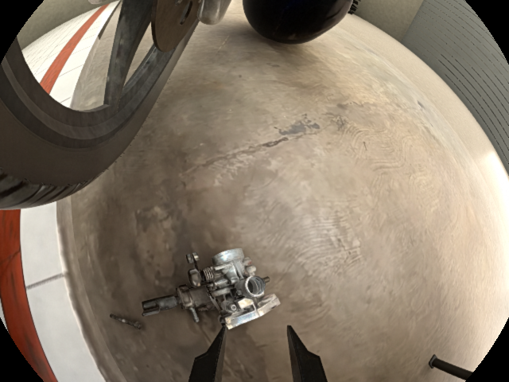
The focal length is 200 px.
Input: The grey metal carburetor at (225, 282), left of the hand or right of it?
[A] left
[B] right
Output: A
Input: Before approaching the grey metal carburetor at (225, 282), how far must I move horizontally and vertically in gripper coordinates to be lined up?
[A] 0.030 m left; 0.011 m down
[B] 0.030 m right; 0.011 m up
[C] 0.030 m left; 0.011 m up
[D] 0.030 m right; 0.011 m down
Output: A
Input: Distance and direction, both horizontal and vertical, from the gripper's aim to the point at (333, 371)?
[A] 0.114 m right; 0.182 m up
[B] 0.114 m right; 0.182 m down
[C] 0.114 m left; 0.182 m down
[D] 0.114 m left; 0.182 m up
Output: B
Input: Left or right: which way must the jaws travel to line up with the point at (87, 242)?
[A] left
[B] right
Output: A
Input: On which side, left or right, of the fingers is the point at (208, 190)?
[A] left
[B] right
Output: A
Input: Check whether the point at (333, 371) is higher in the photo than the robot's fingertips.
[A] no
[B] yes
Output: A
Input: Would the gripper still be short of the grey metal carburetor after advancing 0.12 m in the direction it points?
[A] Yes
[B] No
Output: B
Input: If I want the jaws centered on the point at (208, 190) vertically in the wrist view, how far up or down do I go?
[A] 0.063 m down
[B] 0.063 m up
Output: B
